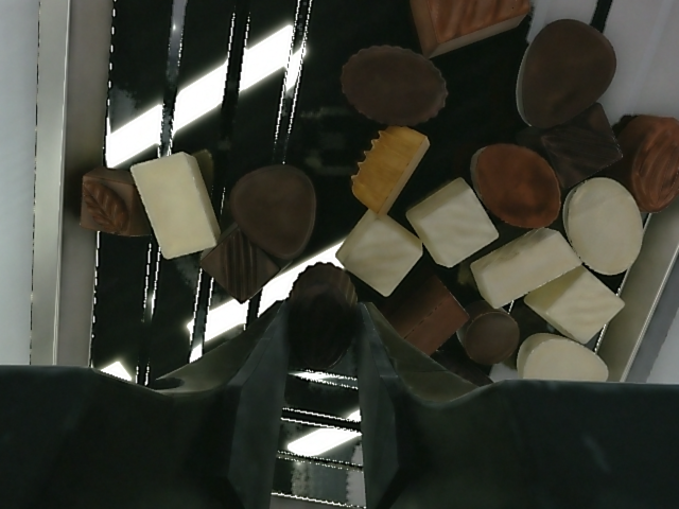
Find the distance between the brown cube chocolate at (117, 215) and the camera.
15.6 centimeters
Please compare the white bar chocolate at (171, 202) and the spot at (382, 471) and say which is nearer to the camera.
the spot at (382, 471)
what is distance of the white oval chocolate at (602, 248) to the camera
16.8 centimeters
please estimate depth for the dark chocolate at (552, 89)
14.8 centimeters
What distance separates the spot at (381, 188) from the camera?
15.1 centimeters
Estimate the camera's range to the spot at (422, 205).
17.0 centimeters
Need depth of the spot at (526, 42) from the camera.
15.9 centimeters
